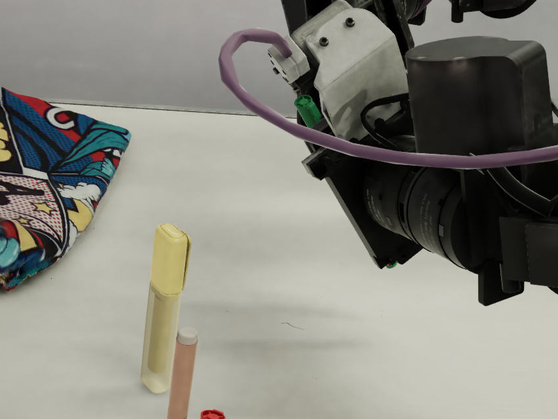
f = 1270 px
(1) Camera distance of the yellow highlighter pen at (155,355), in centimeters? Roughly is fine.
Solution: 82
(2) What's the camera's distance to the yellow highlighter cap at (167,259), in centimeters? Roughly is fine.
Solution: 79
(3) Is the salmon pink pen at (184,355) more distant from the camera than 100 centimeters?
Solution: no
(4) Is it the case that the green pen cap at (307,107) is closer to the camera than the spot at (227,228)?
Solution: yes
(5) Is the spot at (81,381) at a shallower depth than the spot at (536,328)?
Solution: yes
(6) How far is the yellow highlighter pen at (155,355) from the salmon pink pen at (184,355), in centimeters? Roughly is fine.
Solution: 13
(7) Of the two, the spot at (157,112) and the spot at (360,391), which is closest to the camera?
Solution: spot at (360,391)
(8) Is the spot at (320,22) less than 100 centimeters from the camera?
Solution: yes
